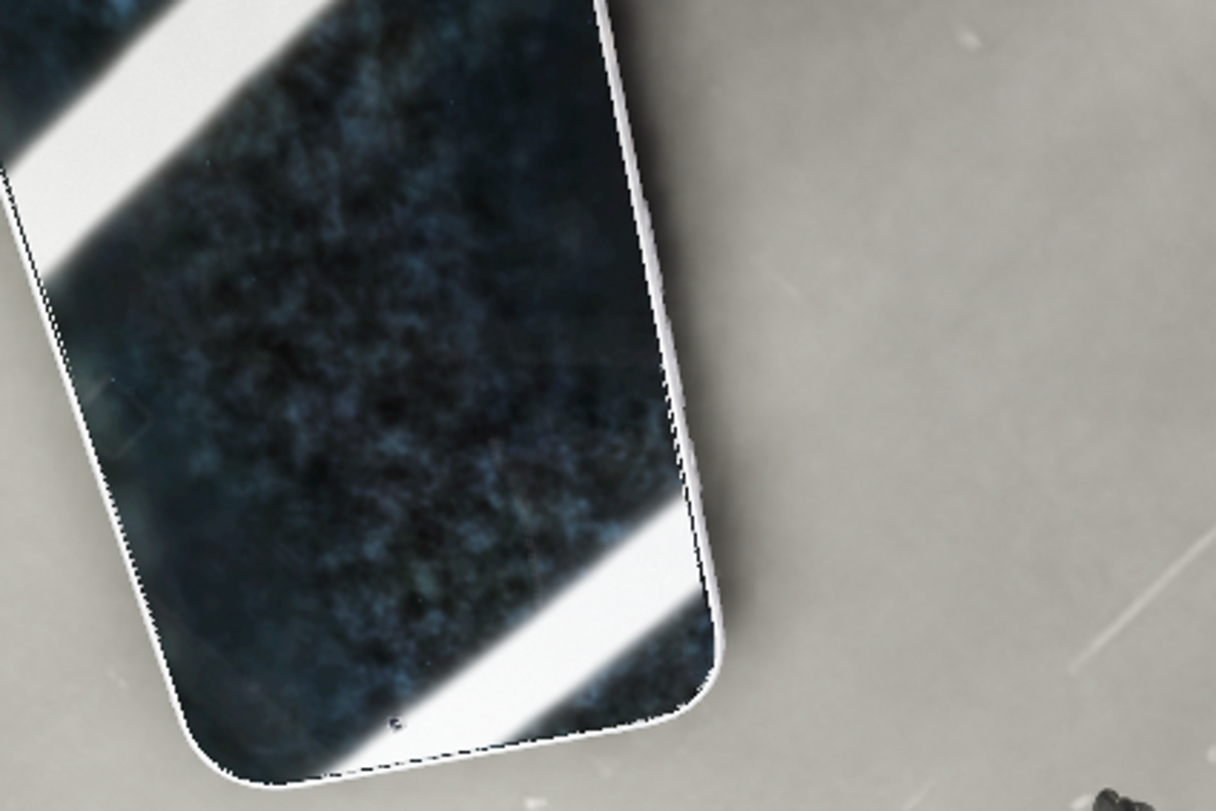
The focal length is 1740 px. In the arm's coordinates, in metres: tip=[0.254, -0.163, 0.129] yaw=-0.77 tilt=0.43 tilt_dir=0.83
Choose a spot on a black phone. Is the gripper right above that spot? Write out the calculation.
Black phone: pixel (311, 288)
Going straight down, the gripper lands at: (574, 391)
Gap right in the image ~ -0.031 m
Gap up in the image ~ 0.010 m
Image right, in the arm's axes = (cos(yaw), sin(yaw)) = (cos(-0.77), sin(-0.77)) = (0.718, -0.696)
Image up, in the arm's axes = (-sin(yaw), cos(yaw)) = (0.696, 0.718)
Move = gap right * image right + gap up * image up = -0.031 * (0.718, -0.696) + 0.010 * (0.696, 0.718) = (-0.015, 0.029) m
New position = tip + move = (0.254, -0.163) + (-0.015, 0.029) = (0.239, -0.134) m
Distance to move = sqrt((-0.015)**2 + 0.029**2) = 0.033 m
Lined up (within 0.02 m)? 0.033 >= 0.02, so no
